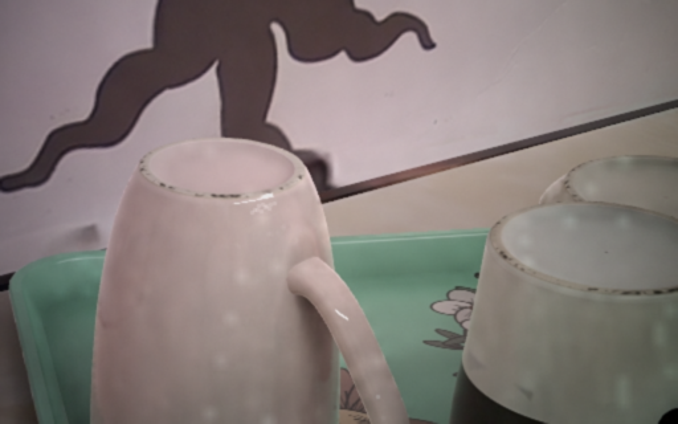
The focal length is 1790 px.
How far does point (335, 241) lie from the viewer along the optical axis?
72.9 cm

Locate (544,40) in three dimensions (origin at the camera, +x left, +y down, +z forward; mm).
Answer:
(-111, -93, 970)

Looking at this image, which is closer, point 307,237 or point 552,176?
point 307,237

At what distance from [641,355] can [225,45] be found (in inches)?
14.90

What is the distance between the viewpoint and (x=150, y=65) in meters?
0.794

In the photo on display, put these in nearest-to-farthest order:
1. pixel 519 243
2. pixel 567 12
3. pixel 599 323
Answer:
pixel 599 323
pixel 519 243
pixel 567 12

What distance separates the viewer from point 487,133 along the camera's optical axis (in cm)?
95.7

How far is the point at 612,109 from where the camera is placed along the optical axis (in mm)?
1030

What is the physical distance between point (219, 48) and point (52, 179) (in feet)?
0.335

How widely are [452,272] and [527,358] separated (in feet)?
0.810

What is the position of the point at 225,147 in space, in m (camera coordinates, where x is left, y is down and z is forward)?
(0.036, -0.020, 0.570)

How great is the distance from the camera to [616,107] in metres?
1.032

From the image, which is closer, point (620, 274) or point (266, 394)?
point (620, 274)

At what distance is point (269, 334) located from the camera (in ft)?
1.758

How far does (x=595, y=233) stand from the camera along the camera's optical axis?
0.524 meters

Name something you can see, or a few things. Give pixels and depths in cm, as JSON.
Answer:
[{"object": "pink mug", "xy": [242, 239], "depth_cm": 52.8}]

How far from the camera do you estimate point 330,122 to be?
0.876m

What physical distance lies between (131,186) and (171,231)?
0.082 ft
